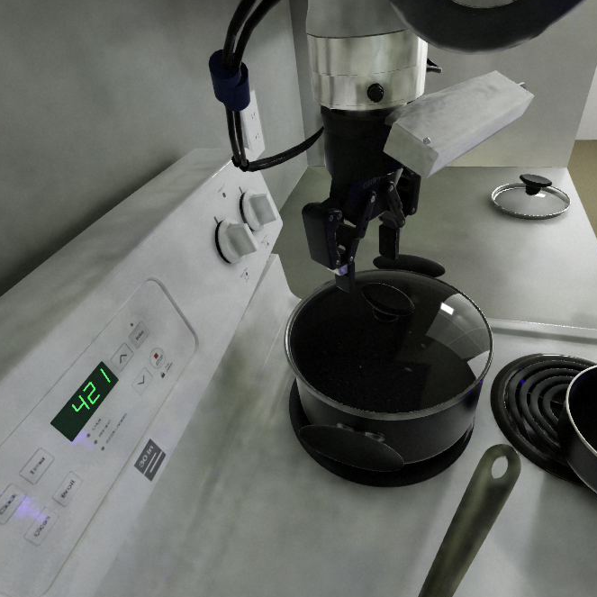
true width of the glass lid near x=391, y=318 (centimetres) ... 22.7
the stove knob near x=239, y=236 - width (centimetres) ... 4.2
